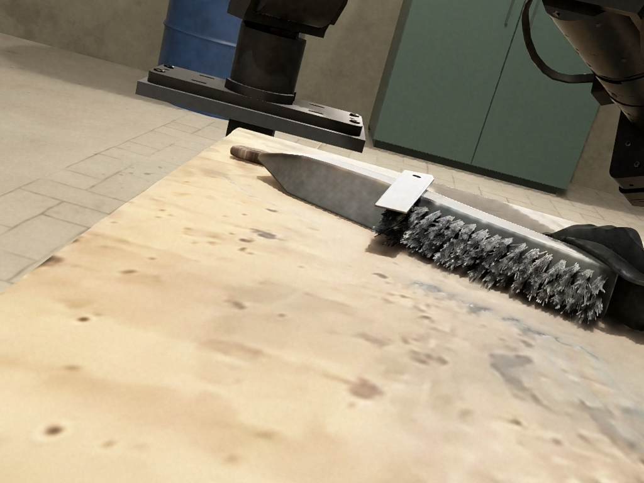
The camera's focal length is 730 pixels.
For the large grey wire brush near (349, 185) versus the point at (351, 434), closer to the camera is the point at (351, 434).
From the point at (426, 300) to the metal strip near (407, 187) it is 8.8 cm.
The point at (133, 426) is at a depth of 19.0 cm.
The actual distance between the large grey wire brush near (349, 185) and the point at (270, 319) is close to 15.9 cm.
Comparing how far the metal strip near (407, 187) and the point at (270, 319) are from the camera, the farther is the metal strip near (407, 187).
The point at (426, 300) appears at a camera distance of 32.8 cm.
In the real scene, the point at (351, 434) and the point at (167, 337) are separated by 6.9 cm, point to point.
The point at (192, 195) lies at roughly 38.3 cm from the camera.
